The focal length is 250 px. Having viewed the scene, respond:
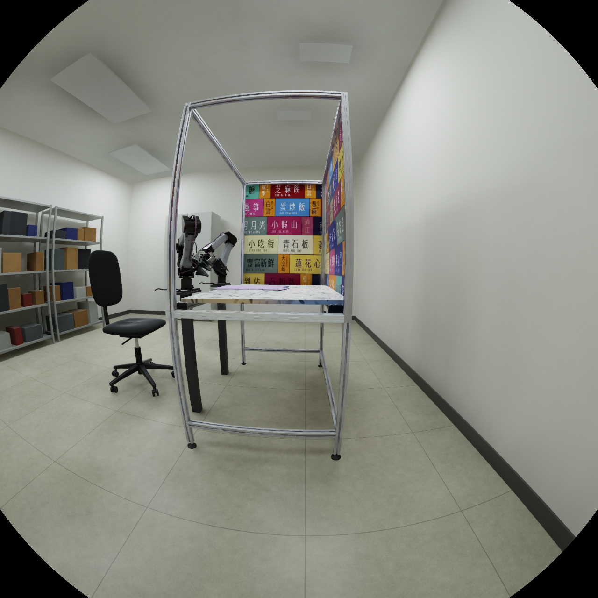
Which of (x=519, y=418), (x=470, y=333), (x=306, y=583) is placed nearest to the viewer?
(x=306, y=583)

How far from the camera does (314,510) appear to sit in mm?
707

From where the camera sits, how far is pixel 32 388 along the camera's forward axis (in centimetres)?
109.9

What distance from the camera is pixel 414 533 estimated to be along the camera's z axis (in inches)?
21.10

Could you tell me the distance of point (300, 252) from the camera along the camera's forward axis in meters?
2.149

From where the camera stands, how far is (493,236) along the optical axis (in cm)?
94.3

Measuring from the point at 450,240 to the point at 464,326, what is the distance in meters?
0.543

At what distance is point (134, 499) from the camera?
24.15 inches

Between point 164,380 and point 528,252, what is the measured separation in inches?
95.63

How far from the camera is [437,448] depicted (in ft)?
3.263

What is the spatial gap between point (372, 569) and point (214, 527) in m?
0.548

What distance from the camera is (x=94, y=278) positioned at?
1.389 metres

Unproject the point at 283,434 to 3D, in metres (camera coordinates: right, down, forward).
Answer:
(-0.070, 0.606, 1.012)

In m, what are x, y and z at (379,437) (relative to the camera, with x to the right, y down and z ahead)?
(0.428, 0.743, 1.160)

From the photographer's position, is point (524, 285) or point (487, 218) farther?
point (487, 218)

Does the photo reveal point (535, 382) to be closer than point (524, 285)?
Yes

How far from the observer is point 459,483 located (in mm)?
724

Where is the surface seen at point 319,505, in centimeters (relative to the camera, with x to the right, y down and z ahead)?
(7.7, 78.7, 73.1)

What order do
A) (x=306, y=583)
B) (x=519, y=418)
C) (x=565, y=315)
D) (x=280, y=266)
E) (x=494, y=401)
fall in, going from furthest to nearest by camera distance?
(x=280, y=266) → (x=494, y=401) → (x=519, y=418) → (x=565, y=315) → (x=306, y=583)

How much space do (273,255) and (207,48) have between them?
2017 mm

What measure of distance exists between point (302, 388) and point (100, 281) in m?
1.730

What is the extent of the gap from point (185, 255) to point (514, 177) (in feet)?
5.412

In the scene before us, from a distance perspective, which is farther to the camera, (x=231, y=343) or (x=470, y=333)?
(x=231, y=343)
